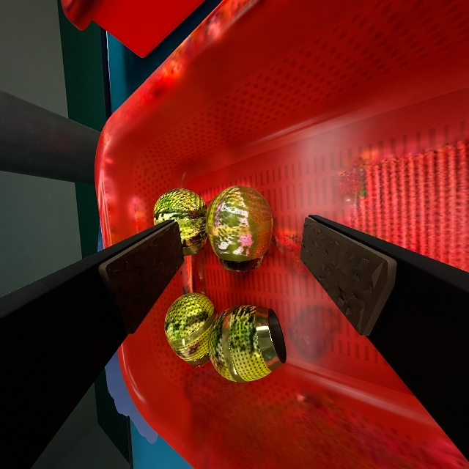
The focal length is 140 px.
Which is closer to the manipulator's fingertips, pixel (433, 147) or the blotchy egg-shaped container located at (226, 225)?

blotchy egg-shaped container located at (226, 225)

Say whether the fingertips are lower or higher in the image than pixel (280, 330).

higher

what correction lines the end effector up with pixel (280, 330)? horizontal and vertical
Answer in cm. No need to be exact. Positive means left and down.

[-4, +10]

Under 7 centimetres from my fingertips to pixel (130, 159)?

no

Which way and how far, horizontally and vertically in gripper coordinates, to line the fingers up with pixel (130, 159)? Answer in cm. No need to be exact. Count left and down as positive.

[+10, -5]

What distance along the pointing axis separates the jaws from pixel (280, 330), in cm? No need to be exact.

2

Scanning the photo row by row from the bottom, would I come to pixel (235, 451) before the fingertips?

yes

